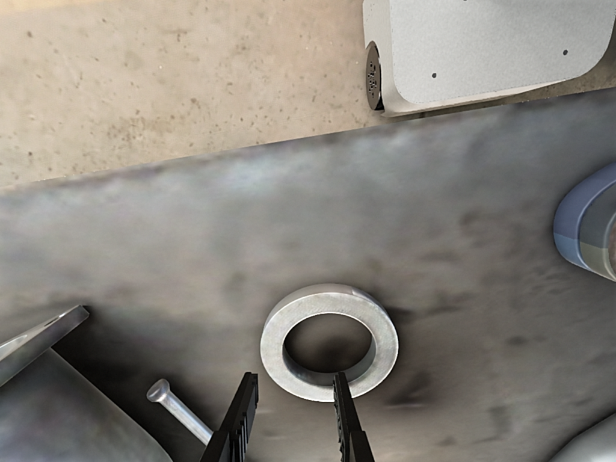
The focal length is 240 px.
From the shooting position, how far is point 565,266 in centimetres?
14.3

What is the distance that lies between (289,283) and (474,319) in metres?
0.124

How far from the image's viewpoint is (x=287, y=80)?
90.2cm

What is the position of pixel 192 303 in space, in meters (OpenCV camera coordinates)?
(-0.075, 0.047, 0.153)

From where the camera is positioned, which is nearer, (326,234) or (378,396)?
(326,234)

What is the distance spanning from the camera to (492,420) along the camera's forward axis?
0.611 feet

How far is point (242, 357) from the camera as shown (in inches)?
6.56

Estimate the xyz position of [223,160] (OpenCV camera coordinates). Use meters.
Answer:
(-0.044, -0.037, 0.124)

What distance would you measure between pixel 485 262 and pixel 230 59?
1.066 m

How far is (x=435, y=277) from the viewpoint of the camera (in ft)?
0.478

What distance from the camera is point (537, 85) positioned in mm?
644

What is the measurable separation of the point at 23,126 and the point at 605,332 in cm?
164.5

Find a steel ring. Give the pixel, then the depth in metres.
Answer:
(280,373), 0.157 metres

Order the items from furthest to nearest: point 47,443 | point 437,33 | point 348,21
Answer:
point 348,21 → point 437,33 → point 47,443

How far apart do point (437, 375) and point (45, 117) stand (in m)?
1.493

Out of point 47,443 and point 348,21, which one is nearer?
point 47,443

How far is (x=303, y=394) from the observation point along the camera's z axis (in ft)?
0.534

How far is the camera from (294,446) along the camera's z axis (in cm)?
19.7
